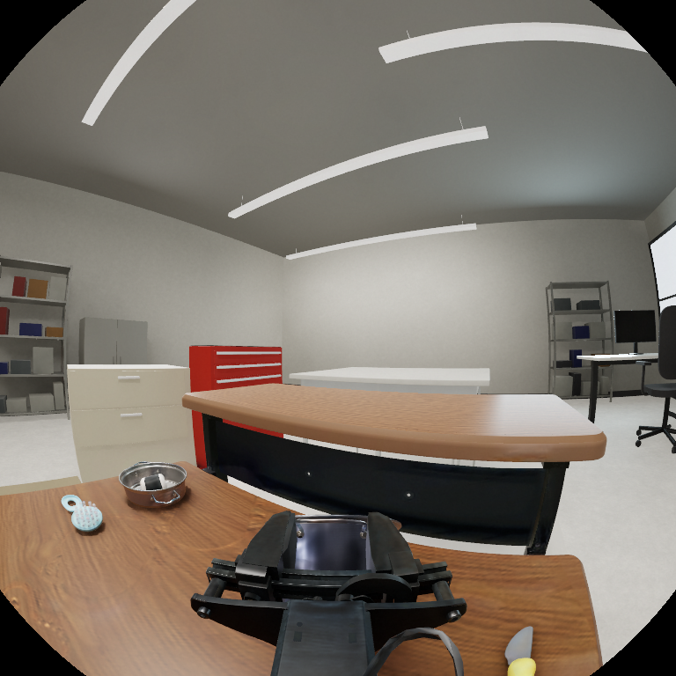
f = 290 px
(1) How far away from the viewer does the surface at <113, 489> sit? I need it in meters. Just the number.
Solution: 0.291
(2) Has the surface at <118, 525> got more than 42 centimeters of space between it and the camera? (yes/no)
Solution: No.
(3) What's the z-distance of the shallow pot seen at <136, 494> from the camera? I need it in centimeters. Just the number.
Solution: 26.6
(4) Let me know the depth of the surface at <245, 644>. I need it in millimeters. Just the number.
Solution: 111
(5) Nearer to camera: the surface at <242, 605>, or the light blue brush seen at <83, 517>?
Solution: surface at <242, 605>
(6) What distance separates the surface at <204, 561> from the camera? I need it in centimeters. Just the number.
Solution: 20.1
